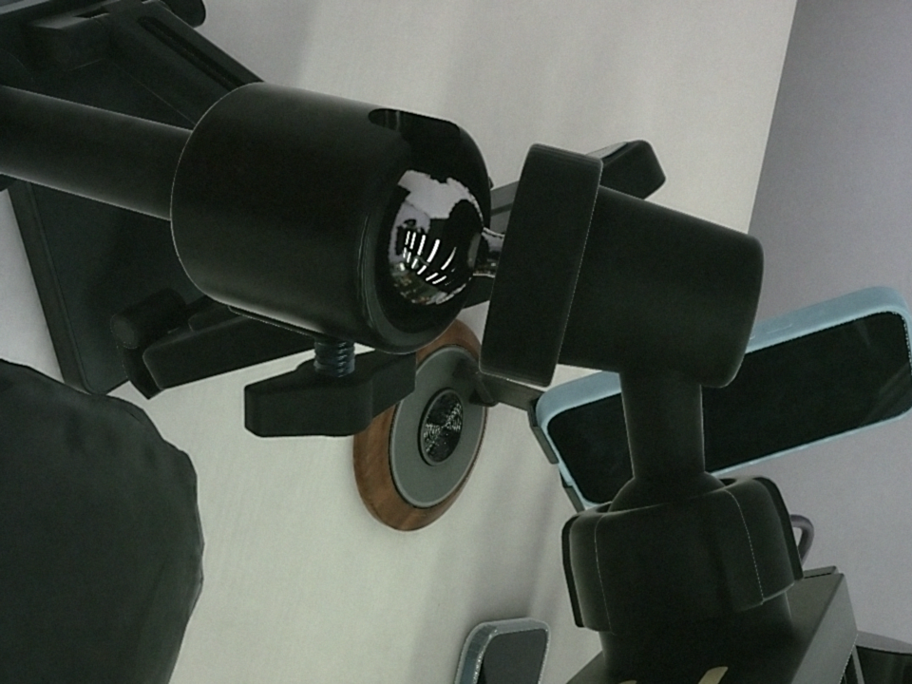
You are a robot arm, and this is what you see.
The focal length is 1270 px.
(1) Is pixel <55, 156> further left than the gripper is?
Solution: yes
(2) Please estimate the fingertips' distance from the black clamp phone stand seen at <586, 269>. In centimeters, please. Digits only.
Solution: 4.5
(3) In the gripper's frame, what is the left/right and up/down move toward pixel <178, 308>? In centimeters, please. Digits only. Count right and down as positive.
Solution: (-12.2, 11.6)
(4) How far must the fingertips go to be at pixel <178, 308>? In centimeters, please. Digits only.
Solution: 29.7
